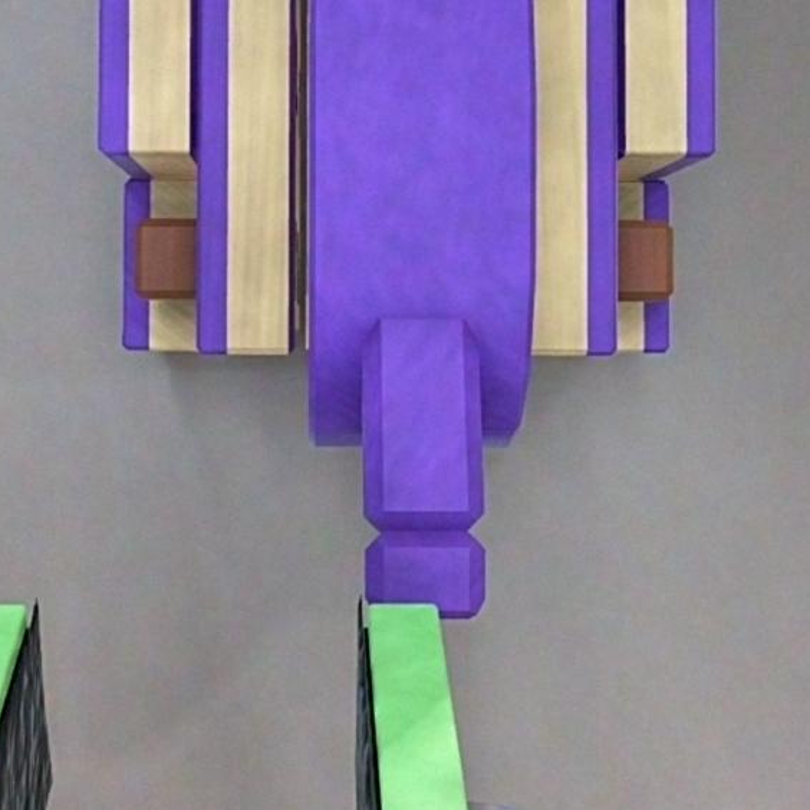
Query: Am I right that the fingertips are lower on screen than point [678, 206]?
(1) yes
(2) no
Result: 1
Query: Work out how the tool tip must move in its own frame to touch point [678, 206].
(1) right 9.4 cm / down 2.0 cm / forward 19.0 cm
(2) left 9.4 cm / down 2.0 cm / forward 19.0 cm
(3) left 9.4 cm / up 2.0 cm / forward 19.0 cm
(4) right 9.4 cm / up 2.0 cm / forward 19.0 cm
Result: 1
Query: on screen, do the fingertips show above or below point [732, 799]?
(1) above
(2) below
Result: 1
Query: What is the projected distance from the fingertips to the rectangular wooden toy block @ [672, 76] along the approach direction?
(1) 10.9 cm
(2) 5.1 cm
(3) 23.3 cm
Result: 1
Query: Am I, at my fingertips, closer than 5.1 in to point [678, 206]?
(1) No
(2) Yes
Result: 1
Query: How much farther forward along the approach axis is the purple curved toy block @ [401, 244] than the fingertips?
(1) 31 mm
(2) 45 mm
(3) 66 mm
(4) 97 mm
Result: 3
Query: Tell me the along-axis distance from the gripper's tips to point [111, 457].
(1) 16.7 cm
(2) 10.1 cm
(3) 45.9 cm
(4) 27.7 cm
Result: 1
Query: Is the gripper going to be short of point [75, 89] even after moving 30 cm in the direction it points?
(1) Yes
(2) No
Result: 2
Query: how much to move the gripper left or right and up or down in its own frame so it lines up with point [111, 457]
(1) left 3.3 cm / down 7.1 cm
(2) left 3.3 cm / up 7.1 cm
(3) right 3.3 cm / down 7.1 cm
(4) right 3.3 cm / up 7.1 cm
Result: 1
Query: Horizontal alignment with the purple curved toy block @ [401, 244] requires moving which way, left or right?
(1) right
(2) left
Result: 1
